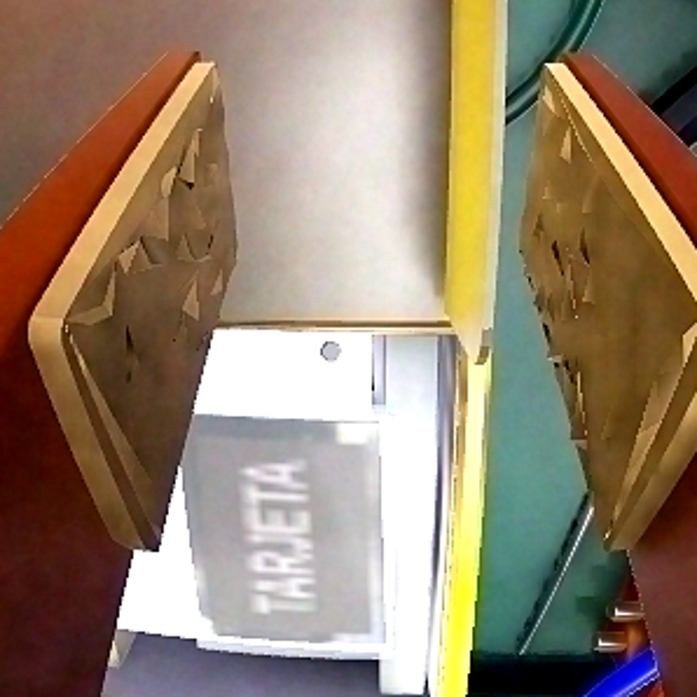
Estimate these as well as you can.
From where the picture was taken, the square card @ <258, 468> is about 209 millimeters away.
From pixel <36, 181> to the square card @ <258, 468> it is 109 millimeters.
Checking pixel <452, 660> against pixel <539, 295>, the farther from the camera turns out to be pixel <452, 660>.
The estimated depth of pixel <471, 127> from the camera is 118 millimeters.
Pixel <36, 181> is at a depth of 164 millimeters.
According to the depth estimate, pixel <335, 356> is 217 millimeters from the camera.
